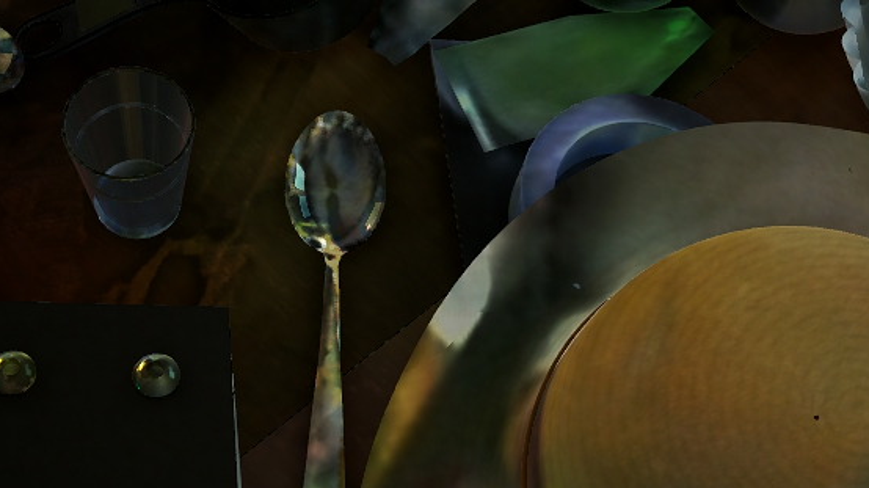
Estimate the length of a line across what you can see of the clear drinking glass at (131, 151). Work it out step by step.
Real span ≈ 5.0 cm
Opposite edges: (80, 175), (196, 121)
Span in pixels = sqrt((196 - 80)^2 + (175 - 121)^2) = 128 px
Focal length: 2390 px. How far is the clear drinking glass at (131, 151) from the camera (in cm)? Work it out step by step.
Distance from the camera = focal length * real span / span in pixels = 2390 * 5.0 / 128 = 93.4 cm
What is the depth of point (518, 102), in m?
1.019
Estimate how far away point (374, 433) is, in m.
0.966
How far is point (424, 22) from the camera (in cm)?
102.2
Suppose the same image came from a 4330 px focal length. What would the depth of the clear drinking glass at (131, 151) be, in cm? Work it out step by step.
Distance from the camera = focal length * real span / span in pixels = 4330 * 5.0 / 128 = 169.1 cm
